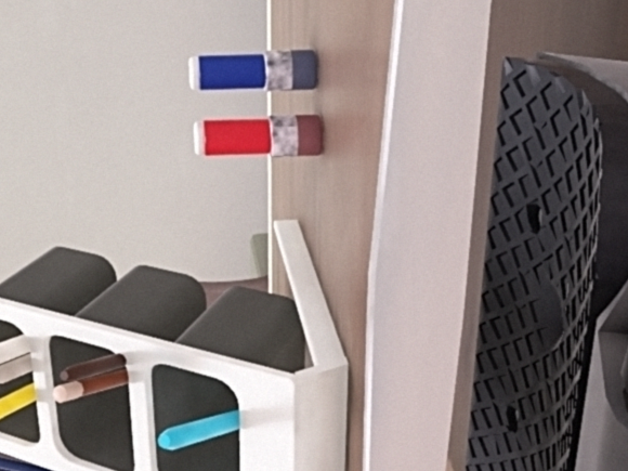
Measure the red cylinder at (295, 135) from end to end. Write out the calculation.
Real size ≈ 2.7 cm
Endpoints: (270, 136), (323, 134)
Size in pixels = √((323 − 270)² + (136 − 134)²) = 53 px
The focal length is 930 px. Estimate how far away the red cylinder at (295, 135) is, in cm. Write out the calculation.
Depth = focal length × real size ÷ size in pixels = 930 × 2.7 ÷ 53 = 47.4 cm
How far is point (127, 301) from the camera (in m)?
0.51
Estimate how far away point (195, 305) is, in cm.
53.1
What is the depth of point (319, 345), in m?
0.45
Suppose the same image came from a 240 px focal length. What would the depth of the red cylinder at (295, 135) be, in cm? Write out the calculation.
Depth = focal length × real size ÷ size in pixels = 240 × 2.7 ÷ 53 = 12.2 cm
